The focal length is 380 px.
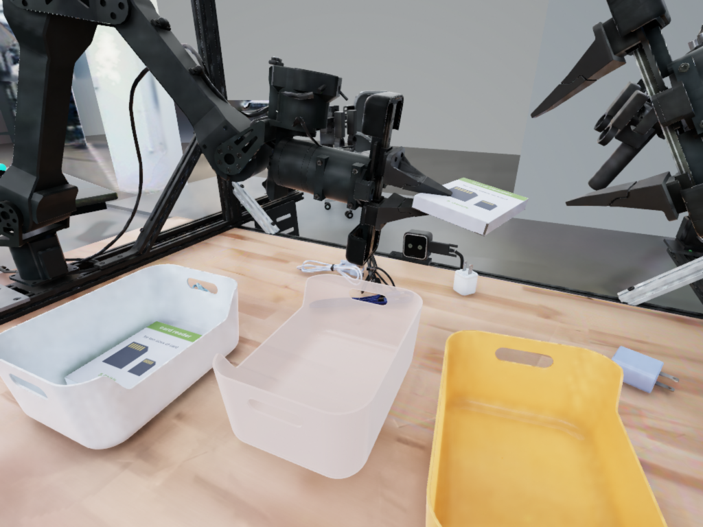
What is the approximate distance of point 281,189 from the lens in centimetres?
47.0

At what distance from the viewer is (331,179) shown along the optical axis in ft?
1.35

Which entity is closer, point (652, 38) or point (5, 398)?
point (652, 38)

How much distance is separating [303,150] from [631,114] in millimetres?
559

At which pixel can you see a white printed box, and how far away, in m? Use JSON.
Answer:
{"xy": [494, 204], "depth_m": 0.392}

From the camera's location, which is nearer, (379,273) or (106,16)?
(106,16)

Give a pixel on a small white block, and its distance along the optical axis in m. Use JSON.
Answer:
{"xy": [465, 279], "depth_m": 0.566}

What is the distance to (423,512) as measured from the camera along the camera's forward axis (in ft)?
0.92

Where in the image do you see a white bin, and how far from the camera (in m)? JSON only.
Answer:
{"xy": [24, 351], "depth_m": 0.359}

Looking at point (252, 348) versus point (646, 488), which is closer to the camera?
point (646, 488)

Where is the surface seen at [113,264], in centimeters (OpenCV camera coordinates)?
(-38.9, 0.2, 62.6)

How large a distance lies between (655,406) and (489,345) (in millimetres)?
188

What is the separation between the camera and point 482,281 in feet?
2.04

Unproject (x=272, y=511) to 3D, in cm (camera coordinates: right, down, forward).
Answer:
(-5.8, 18.3, 28.1)

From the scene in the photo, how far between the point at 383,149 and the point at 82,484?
0.39 metres

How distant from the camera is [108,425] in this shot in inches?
12.21

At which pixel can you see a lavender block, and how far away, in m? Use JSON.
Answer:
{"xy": [644, 375], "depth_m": 0.389}

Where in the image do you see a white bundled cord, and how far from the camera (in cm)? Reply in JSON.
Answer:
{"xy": [338, 269], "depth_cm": 63.4}

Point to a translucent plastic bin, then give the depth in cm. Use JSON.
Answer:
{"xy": [345, 396], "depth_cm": 38.4}

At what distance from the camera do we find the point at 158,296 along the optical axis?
48.5 centimetres

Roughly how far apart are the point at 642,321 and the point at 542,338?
0.16 meters

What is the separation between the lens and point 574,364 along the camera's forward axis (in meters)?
0.33

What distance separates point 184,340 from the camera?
0.44 meters
